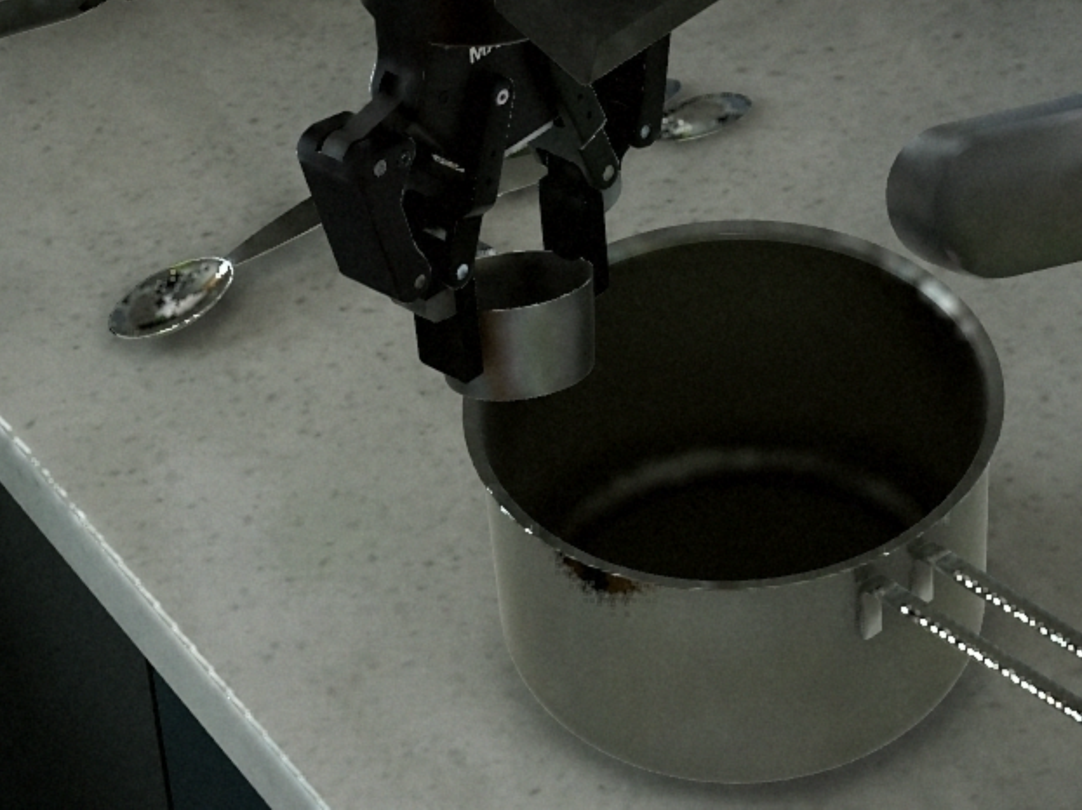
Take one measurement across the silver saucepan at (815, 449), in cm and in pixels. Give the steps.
True size ≈ 18.2 cm
Opposite edges: (806, 224), (828, 770)
Apparent size = √((828 − 806)² + (770 − 224)²) = 546 px
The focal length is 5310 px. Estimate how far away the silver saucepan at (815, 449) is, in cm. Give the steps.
Distance from the camera = focal length × true size / apparent size = 5310 × 18.2 / 546 = 177.0 cm
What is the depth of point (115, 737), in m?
1.95
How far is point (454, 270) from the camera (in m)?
1.59
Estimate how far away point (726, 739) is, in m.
1.66
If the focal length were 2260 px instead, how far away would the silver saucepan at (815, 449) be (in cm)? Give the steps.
Distance from the camera = focal length × true size / apparent size = 2260 × 18.2 / 546 = 75.3 cm
